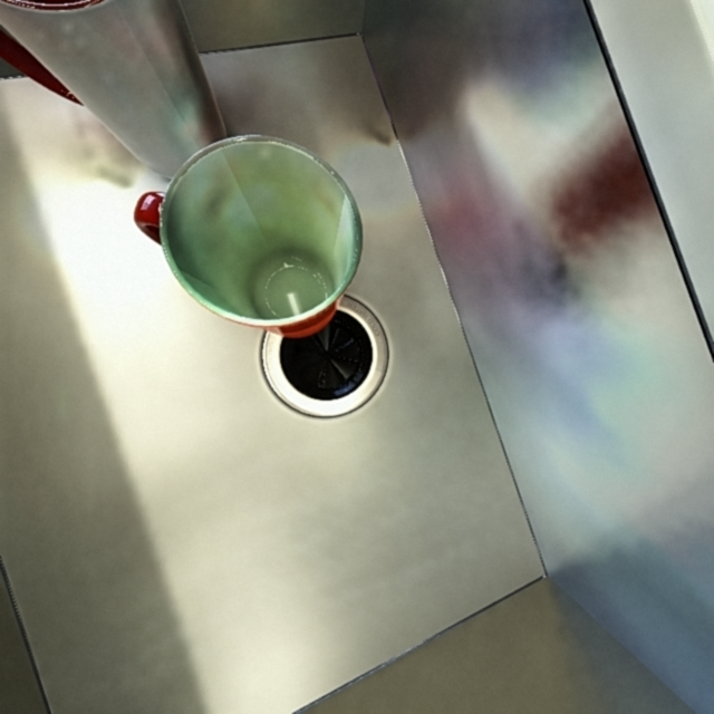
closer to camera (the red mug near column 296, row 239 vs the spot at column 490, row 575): the red mug near column 296, row 239
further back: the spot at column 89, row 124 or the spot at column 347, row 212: the spot at column 89, row 124
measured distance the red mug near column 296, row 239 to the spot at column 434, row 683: 36.6 cm
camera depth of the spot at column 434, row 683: 18.0 cm
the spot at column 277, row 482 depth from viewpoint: 20.0 cm
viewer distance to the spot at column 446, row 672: 18.4 cm
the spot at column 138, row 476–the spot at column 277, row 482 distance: 10.8 cm
